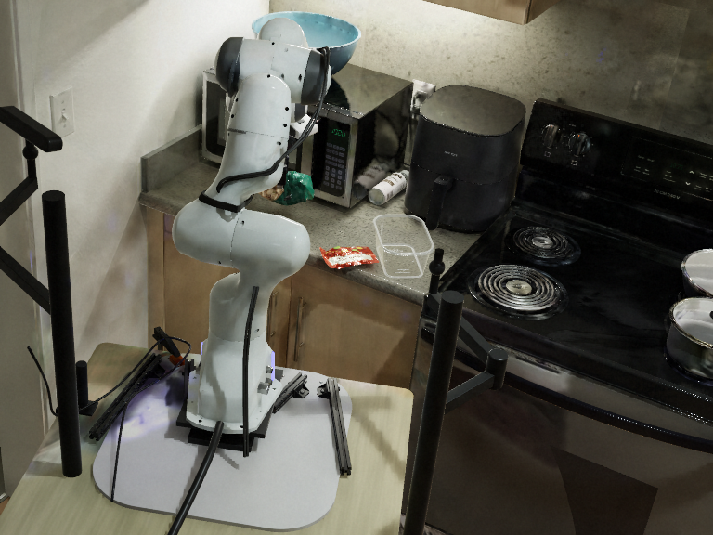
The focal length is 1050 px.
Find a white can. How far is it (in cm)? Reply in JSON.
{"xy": [379, 192], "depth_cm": 281.0}
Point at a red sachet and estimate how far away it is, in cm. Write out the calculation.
Location: (342, 254)
Endpoints: (323, 258), (375, 255)
Apparent size = √((375 − 323)² + (258 − 255)²) = 52 px
Real size ≈ 12.9 cm
Distance from the camera = focal length × real size ÷ apparent size = 1050 × 12.9 ÷ 52 = 260.5 cm
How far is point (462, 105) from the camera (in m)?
2.72
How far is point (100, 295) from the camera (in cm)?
277.0
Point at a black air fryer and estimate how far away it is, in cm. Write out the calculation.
Location: (471, 161)
Endpoints: (453, 232), (478, 88)
Apparent size = √((478 − 453)² + (232 − 88)²) = 146 px
Real size ≈ 39.3 cm
Distance from the camera = focal length × real size ÷ apparent size = 1050 × 39.3 ÷ 146 = 282.6 cm
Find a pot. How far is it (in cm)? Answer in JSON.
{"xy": [681, 352], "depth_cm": 218.4}
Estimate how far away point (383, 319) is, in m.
2.60
